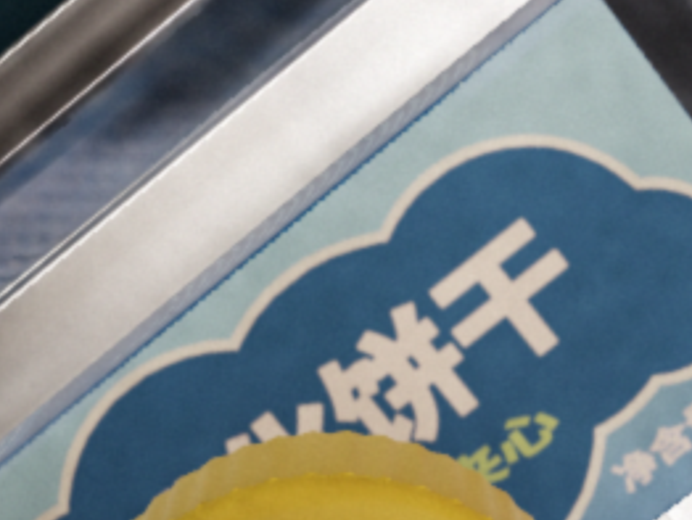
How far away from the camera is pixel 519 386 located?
0.223 m

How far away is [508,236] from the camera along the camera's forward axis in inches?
8.69

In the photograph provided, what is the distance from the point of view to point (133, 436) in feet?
0.731

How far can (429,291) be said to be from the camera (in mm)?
221

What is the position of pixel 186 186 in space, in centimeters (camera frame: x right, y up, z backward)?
(-2.2, 1.0, -26.6)

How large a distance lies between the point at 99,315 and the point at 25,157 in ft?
0.098

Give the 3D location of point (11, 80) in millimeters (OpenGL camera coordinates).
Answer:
(-43, 23, -246)

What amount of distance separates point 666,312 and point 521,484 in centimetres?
2.6

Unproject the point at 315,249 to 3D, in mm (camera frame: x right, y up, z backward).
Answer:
(-4, 1, -221)

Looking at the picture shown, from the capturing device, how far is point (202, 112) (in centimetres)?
26.2

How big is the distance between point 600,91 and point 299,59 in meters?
0.058

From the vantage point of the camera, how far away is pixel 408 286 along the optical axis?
22.1 centimetres

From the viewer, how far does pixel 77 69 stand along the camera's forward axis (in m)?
0.246

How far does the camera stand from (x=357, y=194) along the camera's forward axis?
22.0 cm

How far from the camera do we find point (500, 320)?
22.2 cm
